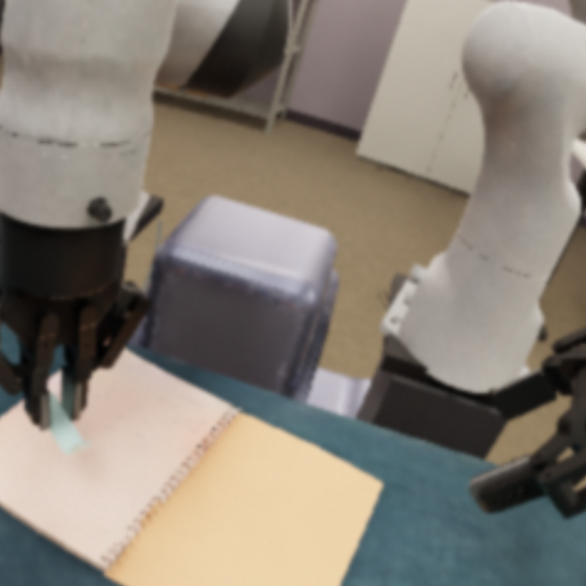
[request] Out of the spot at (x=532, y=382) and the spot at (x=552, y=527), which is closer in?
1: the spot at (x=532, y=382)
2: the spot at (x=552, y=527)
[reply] 1
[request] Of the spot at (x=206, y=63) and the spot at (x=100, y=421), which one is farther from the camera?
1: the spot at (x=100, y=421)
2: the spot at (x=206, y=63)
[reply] 1
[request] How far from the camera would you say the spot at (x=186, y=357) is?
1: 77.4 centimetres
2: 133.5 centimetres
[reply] 1
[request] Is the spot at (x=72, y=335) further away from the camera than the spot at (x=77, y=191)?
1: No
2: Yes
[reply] 2
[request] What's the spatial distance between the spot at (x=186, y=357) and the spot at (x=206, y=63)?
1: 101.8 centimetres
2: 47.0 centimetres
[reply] 2
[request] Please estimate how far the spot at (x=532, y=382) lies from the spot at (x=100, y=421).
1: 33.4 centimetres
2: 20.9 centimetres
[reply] 1
